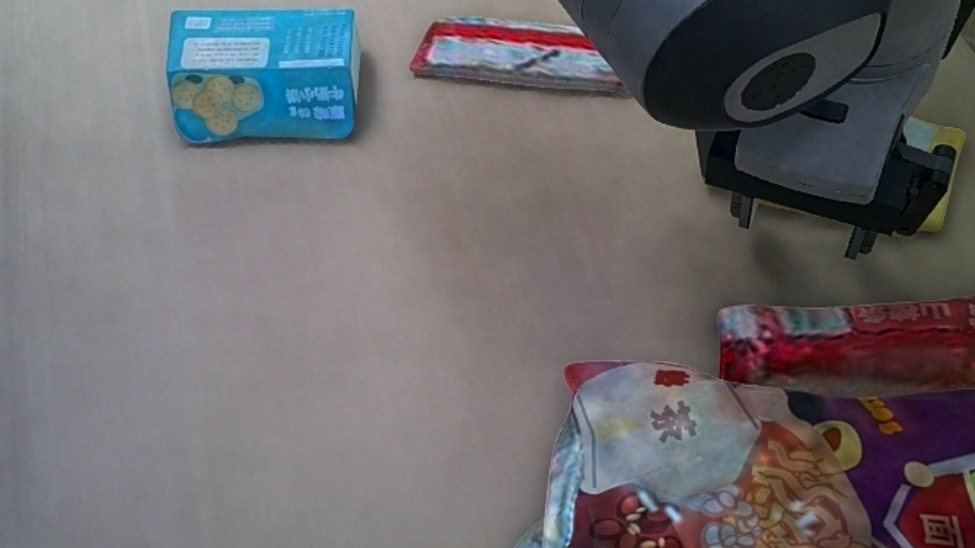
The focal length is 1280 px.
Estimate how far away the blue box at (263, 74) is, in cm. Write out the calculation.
Real size ≈ 12.2 cm
Endpoints: (166, 76), (358, 74)
Size in the image = √((358 - 166)² + (76 - 74)²) = 192 px
Distance from the camera = focal length × real size / size in the image = 1280 × 12.2 / 192 = 81.3 cm
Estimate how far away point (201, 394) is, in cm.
70.9
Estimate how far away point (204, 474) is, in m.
0.677
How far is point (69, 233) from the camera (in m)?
0.781
